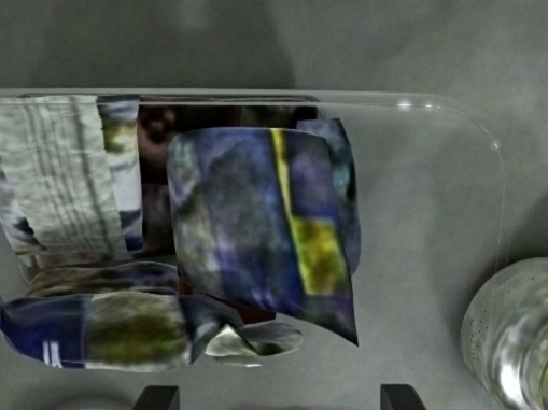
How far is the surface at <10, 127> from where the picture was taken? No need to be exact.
18 centimetres
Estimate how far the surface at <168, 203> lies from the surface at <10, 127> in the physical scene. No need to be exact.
10 centimetres
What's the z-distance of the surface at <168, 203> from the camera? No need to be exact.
27 centimetres
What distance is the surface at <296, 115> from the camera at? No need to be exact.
26 centimetres
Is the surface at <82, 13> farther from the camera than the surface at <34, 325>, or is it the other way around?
The surface at <82, 13>
